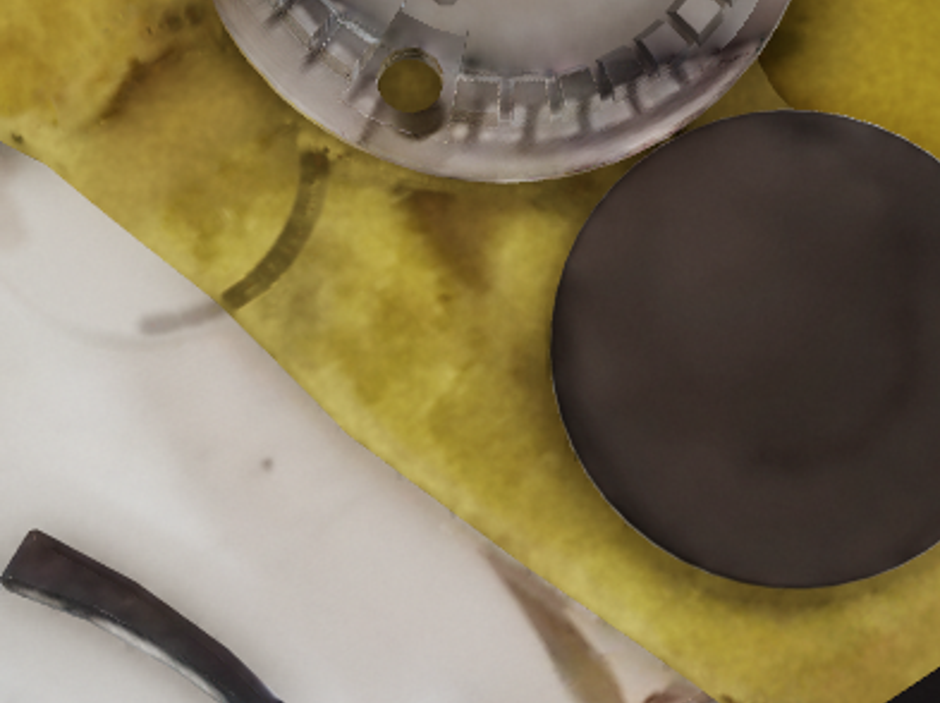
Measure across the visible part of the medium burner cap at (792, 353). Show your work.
Real size ≈ 7.6 cm
Endpoints: (792, 110), (792, 590)
Size in pixels = 590 − 110 = 480 px
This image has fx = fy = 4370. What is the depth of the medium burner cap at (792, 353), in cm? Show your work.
Depth = focal length × real size / size in pixels = 4370 × 7.6 / 480 = 69.2 cm
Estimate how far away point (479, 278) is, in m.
0.682
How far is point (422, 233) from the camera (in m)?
0.683
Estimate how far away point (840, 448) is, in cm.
67.7
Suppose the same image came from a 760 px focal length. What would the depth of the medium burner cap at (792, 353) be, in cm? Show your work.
Depth = focal length × real size / size in pixels = 760 × 7.6 / 480 = 12.0 cm
